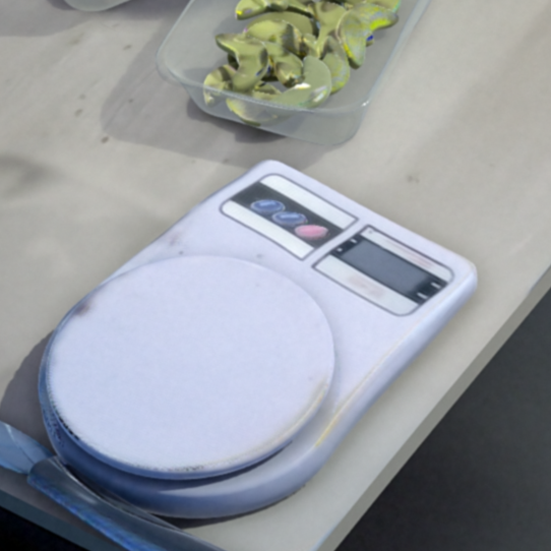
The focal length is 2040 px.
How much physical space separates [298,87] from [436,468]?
233 mm

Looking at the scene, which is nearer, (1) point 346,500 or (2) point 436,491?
(1) point 346,500

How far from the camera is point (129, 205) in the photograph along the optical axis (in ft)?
3.808

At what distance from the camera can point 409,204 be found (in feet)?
3.754

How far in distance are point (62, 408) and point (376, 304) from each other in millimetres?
173

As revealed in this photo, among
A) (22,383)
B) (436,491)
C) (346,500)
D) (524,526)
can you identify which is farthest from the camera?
(524,526)

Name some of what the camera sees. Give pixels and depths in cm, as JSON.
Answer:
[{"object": "white kitchen scale", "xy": [297, 321], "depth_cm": 104.4}, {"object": "palette knife", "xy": [182, 548], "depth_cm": 96.6}, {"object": "crescent cookie", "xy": [251, 65], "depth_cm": 119.8}]

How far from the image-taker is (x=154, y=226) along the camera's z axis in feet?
3.766

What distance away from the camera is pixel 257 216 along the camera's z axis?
1115 mm

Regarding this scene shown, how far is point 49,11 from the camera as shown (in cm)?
128.8

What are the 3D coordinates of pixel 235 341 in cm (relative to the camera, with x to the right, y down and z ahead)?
(-2.0, 3.3, 103.9)

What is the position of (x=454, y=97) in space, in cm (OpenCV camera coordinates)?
(10.6, -10.5, 120.4)

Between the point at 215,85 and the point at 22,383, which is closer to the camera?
the point at 22,383

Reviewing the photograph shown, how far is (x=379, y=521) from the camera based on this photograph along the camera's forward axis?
1117 millimetres

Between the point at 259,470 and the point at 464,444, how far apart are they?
0.732 ft

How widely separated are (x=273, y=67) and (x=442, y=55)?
104mm

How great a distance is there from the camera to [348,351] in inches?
40.98

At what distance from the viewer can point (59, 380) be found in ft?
3.374
